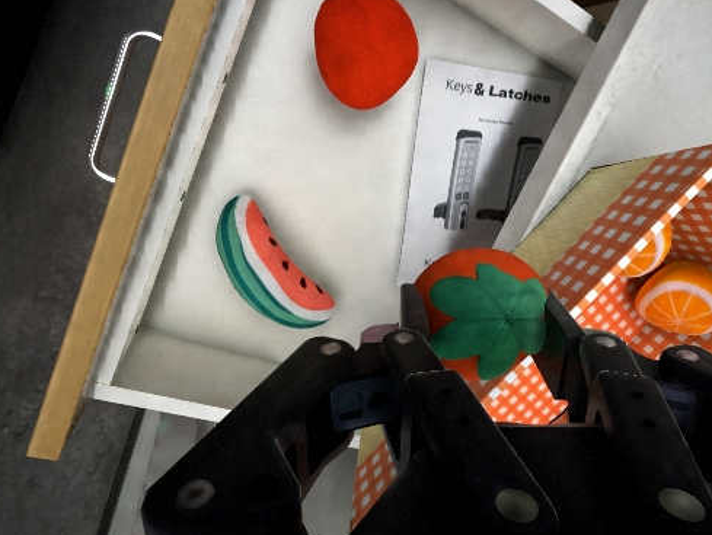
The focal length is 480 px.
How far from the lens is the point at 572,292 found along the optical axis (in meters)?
0.221

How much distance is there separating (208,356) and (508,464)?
1.321ft

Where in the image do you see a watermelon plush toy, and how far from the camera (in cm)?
(296, 306), 40.5 cm

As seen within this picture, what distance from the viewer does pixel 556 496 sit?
0.077 meters

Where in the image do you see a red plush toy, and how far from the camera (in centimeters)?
(382, 50), 31.9 centimeters

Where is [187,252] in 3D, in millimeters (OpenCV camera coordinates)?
(-145, -13, 430)

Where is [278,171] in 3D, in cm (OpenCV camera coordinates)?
(-6.5, -8.3, 42.1)

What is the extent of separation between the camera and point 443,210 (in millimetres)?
456

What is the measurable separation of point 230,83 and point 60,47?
797 mm

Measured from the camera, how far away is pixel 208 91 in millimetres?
304

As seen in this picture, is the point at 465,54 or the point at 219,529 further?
the point at 465,54

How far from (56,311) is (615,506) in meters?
1.286

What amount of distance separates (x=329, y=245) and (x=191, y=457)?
372 mm

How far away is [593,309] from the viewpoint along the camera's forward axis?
335 mm

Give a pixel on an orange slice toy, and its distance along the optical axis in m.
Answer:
[676,302], 0.289 m

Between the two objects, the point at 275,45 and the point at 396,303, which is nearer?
the point at 275,45

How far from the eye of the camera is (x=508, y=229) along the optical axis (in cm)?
32.6

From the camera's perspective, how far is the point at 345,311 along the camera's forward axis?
47.9 centimetres

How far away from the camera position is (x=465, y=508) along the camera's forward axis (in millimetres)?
72

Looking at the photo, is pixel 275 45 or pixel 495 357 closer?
pixel 495 357
